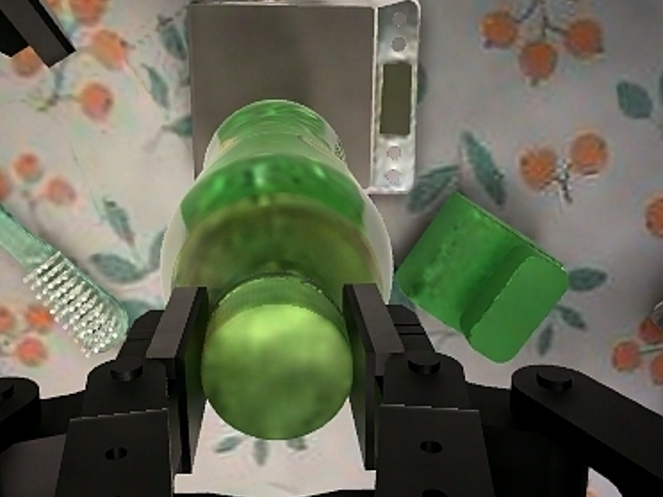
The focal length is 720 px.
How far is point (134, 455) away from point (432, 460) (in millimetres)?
33

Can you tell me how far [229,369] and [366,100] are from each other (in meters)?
0.27

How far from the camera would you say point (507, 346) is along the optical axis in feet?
1.27

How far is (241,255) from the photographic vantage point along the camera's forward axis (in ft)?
0.52

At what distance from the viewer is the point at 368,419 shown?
0.12 m

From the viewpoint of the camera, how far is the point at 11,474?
102mm

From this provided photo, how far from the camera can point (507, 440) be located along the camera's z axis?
0.351ft

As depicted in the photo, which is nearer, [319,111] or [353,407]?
[353,407]

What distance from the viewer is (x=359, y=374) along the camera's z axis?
0.429 ft

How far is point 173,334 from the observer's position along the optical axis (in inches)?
5.00

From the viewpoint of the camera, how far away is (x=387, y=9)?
1.226ft

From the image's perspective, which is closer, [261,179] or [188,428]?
[188,428]

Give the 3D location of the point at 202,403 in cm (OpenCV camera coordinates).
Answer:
(-2.5, 3.0, 14.1)

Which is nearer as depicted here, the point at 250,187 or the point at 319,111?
the point at 250,187

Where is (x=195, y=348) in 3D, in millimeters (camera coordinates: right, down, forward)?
(-25, 18, 132)

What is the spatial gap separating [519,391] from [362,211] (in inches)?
3.24

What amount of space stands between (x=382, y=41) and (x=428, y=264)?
0.12 m

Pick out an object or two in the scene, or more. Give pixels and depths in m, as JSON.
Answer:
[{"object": "light green brush", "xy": [86, 303], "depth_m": 0.408}, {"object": "green toy block", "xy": [462, 273], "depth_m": 0.394}]
